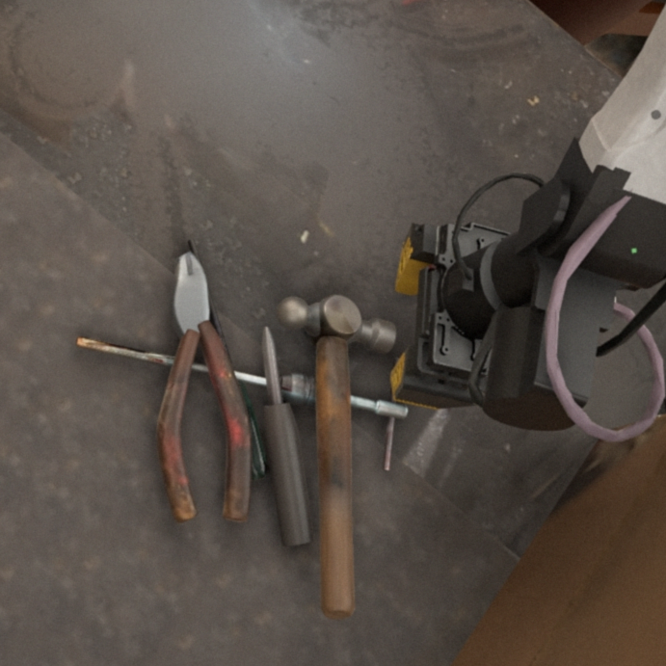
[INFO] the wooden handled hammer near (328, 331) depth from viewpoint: 1.30 meters
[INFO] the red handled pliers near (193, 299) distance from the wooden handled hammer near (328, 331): 0.09 meters
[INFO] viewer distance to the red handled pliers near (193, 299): 1.27 meters
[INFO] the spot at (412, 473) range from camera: 1.33 meters
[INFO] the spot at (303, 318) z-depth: 1.29 meters
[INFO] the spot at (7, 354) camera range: 1.26 meters
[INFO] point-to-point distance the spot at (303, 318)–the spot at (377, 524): 0.15 meters
